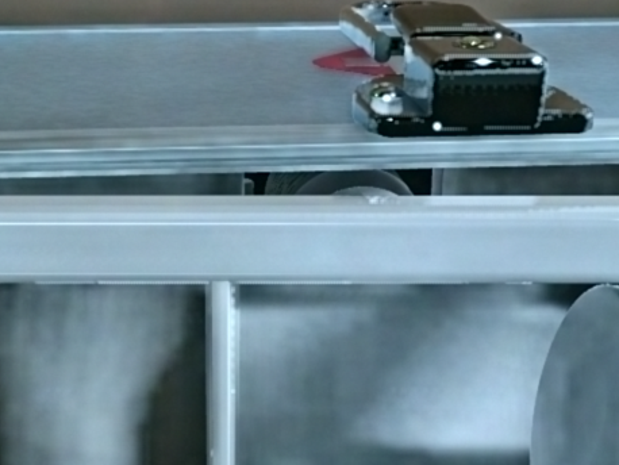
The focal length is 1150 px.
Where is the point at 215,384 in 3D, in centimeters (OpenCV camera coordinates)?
(-0.9, 1.4, 10.8)

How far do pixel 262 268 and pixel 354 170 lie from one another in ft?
0.50

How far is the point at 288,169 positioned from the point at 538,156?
0.122 feet

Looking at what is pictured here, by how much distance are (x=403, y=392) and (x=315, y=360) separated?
1.2 centimetres

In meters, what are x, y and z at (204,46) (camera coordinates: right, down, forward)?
(-0.022, -0.039, 0.246)

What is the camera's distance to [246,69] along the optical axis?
0.733 feet

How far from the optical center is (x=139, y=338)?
5.52 inches

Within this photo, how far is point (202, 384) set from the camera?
14.3cm

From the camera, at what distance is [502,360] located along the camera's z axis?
14.4 cm

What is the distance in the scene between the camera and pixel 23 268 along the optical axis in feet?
0.34

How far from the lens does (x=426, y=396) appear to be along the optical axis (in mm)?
145

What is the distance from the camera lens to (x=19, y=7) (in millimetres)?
274

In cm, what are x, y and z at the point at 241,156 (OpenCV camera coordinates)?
(-1.0, -1.1, 16.7)

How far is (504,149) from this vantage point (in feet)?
0.57

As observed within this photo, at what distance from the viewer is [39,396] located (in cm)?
14.2
